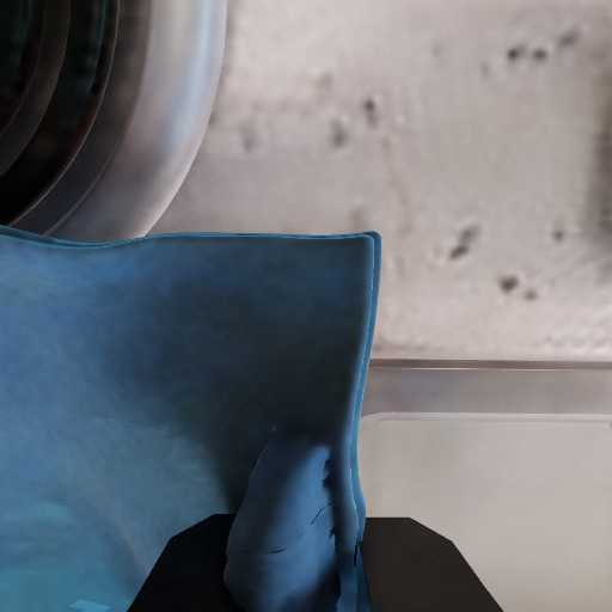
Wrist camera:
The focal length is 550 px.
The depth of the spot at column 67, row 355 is 9 centimetres.
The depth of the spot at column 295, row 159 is 11 centimetres.
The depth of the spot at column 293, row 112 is 11 centimetres.
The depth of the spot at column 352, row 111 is 11 centimetres.
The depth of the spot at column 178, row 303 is 8 centimetres.
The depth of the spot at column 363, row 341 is 7 centimetres.
